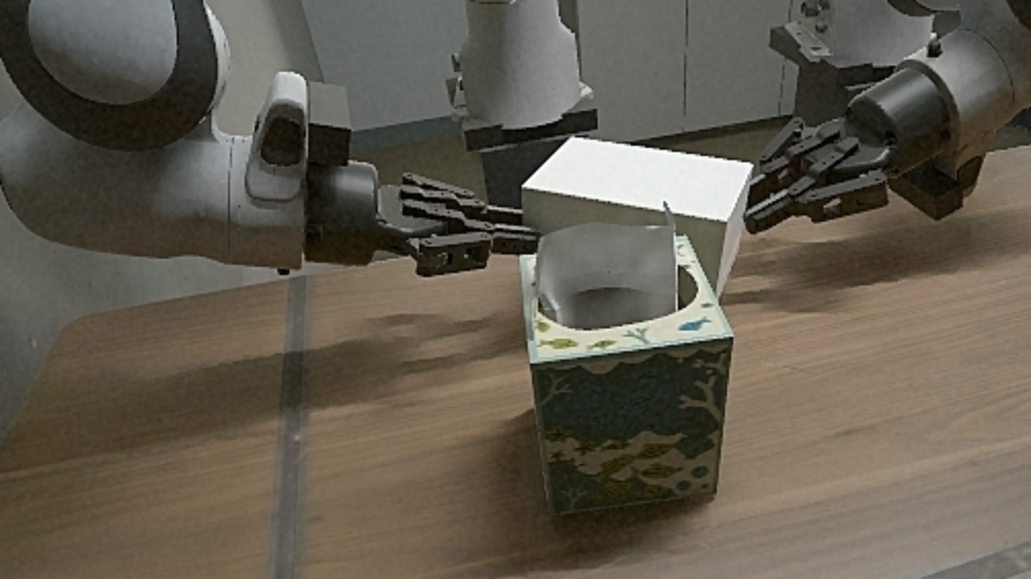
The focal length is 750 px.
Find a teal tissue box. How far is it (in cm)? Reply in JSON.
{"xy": [594, 407], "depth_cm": 42.5}
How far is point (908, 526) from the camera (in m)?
0.457
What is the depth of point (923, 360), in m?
0.572
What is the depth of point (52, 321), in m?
0.694
